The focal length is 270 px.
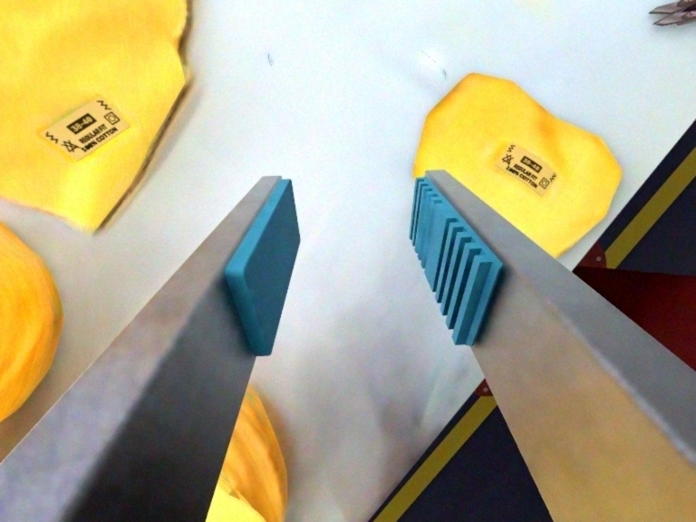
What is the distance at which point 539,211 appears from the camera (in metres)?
0.249

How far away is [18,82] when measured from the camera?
0.188m

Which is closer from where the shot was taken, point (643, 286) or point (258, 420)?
point (258, 420)

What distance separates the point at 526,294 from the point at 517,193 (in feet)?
0.858

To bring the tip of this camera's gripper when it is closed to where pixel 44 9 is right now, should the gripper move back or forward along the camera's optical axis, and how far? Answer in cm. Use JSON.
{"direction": "forward", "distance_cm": 9.5}

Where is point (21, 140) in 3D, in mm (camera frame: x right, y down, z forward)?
(-255, -95, 208)

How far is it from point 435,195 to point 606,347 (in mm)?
47

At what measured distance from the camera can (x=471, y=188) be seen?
0.832 ft

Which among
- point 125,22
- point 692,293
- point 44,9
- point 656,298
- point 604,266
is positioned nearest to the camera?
point 44,9

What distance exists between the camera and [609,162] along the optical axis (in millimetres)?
252

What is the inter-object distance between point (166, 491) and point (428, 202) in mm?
68

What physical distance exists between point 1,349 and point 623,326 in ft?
1.231

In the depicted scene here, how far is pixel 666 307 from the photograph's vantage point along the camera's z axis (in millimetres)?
302

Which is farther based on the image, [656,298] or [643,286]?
[643,286]

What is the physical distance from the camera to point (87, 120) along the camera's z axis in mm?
221

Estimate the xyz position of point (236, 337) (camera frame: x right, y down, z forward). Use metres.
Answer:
(-0.019, 0.013, 0.044)

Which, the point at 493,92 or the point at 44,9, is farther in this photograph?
the point at 493,92

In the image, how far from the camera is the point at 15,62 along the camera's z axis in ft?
0.600

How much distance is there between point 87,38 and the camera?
0.196 meters

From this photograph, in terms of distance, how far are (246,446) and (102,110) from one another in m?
0.303

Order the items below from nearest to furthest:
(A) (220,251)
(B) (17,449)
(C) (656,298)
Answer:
(B) (17,449)
(A) (220,251)
(C) (656,298)

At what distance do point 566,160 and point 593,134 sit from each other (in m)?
0.035

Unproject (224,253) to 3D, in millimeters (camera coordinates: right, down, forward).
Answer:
(-20, -1, 44)

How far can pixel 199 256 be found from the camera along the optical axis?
1.69 inches

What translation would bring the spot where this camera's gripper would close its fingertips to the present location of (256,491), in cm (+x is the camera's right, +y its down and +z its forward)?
(-7.4, 20.0, 12.7)

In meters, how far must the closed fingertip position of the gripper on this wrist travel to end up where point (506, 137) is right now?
0.245

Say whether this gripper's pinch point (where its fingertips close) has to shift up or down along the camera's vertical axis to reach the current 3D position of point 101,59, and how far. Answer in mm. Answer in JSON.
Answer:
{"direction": "up", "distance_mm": 140}
